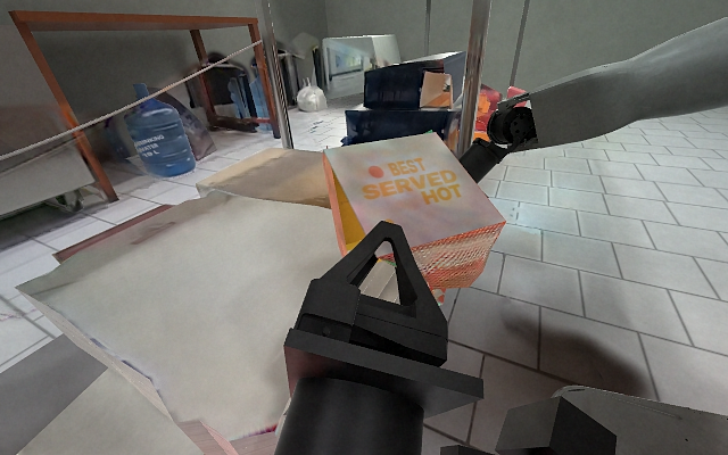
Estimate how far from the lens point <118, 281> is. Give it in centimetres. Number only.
34.4
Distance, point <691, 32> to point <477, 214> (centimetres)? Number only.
42.7
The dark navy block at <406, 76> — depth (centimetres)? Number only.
94.9
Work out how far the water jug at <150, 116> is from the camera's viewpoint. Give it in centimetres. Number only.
156.2
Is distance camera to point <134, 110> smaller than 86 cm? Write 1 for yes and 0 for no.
0
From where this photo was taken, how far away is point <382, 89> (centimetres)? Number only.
101.1
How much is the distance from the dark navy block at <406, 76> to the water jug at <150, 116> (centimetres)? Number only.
137.5
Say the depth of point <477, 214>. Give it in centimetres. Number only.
21.8
